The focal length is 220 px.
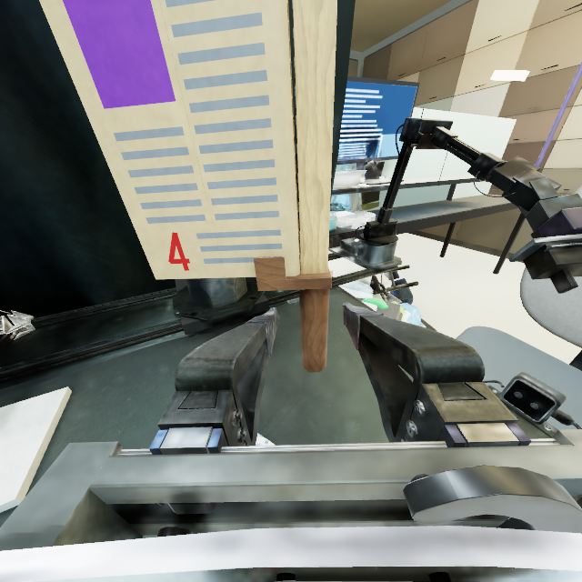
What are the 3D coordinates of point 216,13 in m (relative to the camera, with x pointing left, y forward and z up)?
(0.025, 0.074, 0.093)

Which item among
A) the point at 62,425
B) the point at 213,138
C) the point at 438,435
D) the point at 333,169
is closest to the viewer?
the point at 438,435

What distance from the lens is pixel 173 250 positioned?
0.390 ft

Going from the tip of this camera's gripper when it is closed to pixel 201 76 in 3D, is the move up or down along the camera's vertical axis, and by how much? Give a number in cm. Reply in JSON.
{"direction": "up", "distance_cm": 9.4}

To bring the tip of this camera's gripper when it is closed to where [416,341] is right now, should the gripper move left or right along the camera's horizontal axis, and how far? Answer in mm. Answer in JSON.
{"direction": "right", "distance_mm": 33}

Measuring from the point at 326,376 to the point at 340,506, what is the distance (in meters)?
0.316

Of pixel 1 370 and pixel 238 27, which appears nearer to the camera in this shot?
pixel 238 27

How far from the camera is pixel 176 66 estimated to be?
0.267 feet

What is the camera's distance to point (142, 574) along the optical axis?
0.103 ft

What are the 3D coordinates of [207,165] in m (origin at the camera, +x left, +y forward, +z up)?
(0.037, 0.097, 0.055)

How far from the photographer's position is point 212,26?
0.248 feet

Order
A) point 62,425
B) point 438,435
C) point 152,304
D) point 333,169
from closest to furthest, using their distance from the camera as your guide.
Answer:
point 438,435 → point 62,425 → point 152,304 → point 333,169

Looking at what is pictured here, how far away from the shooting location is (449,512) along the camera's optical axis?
0.039 metres

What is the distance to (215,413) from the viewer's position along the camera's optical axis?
0.218ft

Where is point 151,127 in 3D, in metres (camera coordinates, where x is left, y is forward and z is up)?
(0.058, 0.092, 0.068)

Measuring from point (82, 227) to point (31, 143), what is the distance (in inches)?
6.02

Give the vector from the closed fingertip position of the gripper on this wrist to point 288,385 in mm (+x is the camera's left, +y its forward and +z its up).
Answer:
(17, 203, -139)

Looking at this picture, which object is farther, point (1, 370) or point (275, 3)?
point (1, 370)

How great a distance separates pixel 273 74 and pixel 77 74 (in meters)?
0.076

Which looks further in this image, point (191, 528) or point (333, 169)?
point (333, 169)

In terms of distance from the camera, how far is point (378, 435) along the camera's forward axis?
0.939 feet

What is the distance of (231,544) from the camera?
0.104ft

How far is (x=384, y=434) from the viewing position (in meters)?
0.287

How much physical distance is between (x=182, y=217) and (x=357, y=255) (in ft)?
2.288

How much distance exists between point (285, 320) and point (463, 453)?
0.452m

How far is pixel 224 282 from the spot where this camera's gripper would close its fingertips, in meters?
0.346

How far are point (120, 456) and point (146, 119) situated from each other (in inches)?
4.72
